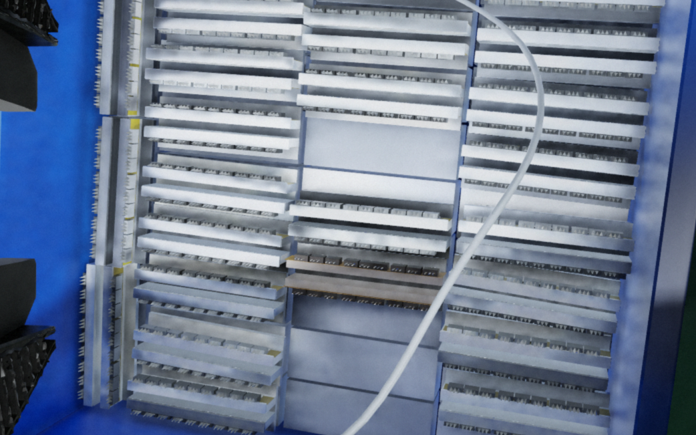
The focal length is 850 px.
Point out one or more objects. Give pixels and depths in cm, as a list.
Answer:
- heat sink [385, 98]: 59.4 cm
- white cable [355, 426]: 31.5 cm

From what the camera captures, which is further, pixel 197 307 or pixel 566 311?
pixel 197 307

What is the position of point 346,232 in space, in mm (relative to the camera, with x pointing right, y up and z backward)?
(-1, -11, -587)

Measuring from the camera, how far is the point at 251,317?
61.2 centimetres

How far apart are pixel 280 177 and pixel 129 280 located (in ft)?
0.511

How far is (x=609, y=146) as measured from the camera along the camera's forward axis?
0.562 metres

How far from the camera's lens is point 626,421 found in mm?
489

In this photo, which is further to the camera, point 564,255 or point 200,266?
point 200,266

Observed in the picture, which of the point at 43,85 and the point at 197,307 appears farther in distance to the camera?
the point at 197,307

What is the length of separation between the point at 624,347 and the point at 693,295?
0.300 metres

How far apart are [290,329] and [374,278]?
0.077m

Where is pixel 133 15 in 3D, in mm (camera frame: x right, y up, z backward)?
(-155, 146, -608)

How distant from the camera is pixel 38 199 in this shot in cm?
57.8

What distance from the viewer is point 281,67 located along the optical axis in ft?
1.923

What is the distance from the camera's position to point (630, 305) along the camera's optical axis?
1.731 feet

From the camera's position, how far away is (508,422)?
57.4 cm

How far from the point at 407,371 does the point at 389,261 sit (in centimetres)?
8.2

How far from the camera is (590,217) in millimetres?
575
